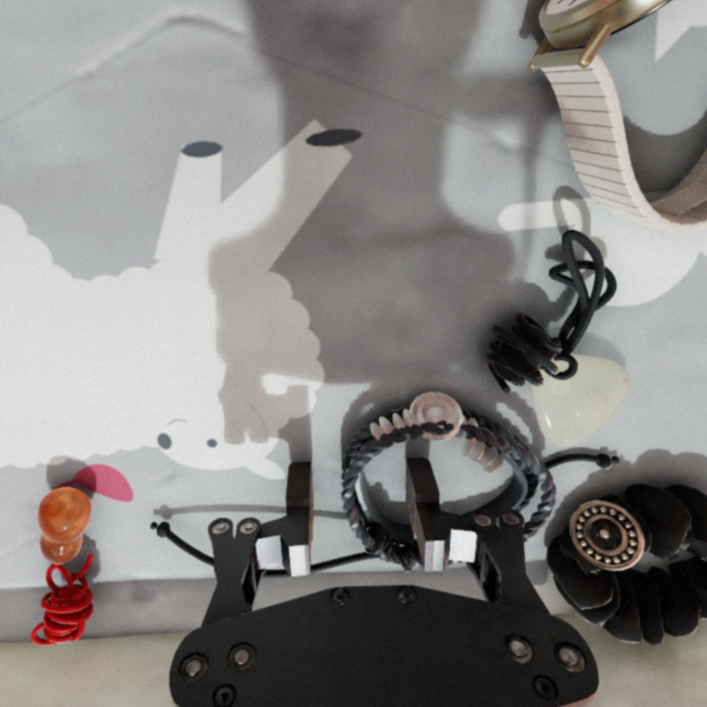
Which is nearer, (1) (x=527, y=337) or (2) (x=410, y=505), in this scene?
(1) (x=527, y=337)

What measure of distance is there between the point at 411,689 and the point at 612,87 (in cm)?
13.3

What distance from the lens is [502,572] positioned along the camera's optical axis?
13.7cm

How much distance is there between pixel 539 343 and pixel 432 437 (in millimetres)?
43

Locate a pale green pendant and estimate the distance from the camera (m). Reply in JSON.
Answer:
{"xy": [575, 414], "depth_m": 0.164}

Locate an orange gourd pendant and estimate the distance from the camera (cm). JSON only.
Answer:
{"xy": [58, 531], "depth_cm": 16.7}

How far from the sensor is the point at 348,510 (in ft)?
0.563

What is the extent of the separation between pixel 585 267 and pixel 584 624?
0.500 ft

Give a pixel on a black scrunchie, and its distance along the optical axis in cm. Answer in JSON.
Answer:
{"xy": [589, 567], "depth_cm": 18.5}

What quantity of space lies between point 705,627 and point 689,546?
0.188 feet

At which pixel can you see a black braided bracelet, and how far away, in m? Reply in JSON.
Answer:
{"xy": [428, 413], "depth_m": 0.162}

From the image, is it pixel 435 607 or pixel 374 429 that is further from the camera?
pixel 374 429

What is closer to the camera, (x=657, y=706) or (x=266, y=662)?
(x=266, y=662)

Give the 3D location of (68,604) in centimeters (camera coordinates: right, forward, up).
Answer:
(-10.4, 18.3, -9.0)

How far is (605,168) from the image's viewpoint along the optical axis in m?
0.121

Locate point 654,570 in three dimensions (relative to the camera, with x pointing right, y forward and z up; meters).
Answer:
(0.116, 0.209, -0.082)

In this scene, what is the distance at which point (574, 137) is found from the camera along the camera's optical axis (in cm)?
12.5

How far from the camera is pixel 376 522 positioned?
0.182m

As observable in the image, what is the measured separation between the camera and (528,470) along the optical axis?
0.595 ft

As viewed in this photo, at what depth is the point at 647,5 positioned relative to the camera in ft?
0.303

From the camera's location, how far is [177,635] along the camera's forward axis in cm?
21.4
